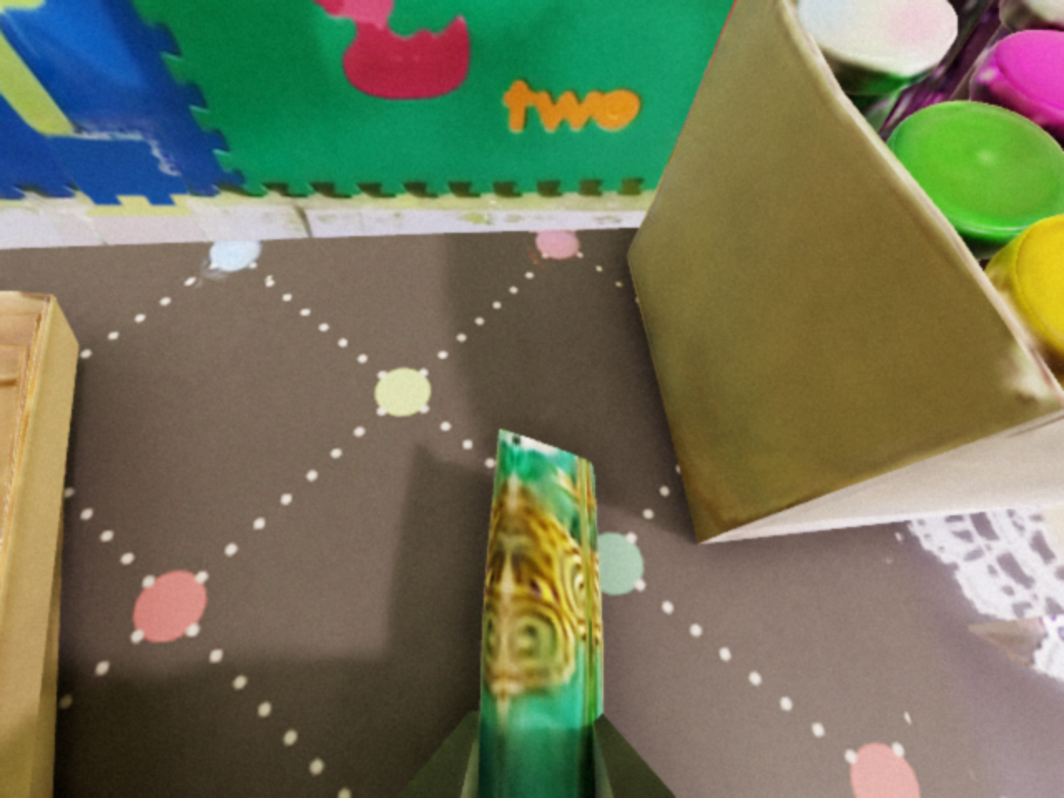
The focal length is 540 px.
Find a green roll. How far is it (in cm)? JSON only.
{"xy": [556, 512], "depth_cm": 9.1}
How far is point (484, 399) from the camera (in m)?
0.143
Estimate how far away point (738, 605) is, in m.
0.124
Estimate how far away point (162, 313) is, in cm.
14.8
